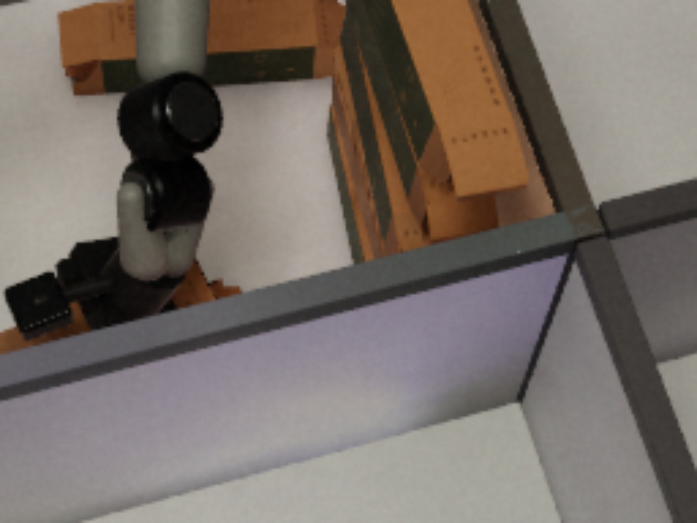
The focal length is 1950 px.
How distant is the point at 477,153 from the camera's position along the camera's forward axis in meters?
1.448

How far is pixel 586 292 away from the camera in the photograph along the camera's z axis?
1.476m

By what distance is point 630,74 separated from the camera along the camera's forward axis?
6.332ft

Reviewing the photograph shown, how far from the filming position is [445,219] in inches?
59.38

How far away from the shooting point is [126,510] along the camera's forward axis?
172.3 cm

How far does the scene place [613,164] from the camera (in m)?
1.888

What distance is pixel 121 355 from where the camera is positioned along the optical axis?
1414 millimetres

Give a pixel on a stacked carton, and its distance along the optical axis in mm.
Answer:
(453, 140), 1446 mm

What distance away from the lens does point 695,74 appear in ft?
6.345

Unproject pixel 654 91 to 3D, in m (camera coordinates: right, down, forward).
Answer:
(0.304, -0.169, 1.924)
